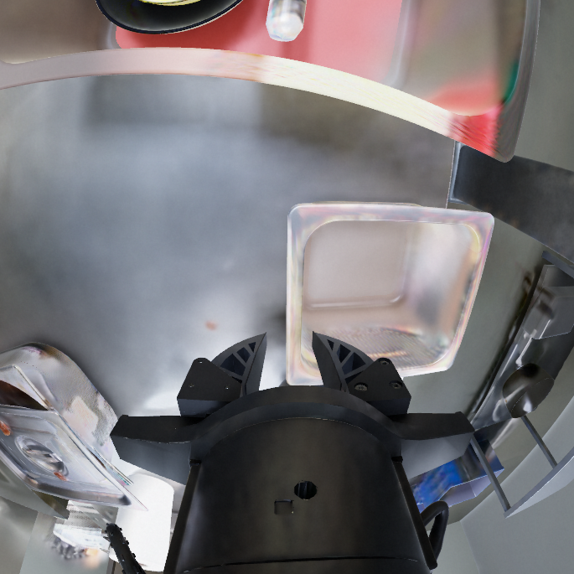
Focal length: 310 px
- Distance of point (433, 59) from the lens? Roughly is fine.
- About 0.20 m.
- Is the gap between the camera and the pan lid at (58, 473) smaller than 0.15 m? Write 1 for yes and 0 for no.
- 0
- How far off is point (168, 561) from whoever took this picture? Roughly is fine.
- It's about 0.06 m away.
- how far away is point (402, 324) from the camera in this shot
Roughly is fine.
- Somewhere near 0.34 m.
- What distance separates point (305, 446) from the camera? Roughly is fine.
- Point (305, 446) sits about 0.07 m away.
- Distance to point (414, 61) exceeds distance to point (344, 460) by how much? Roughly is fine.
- It's 0.15 m deeper.
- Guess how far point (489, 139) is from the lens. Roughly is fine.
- It's roughly 0.14 m from the lens.
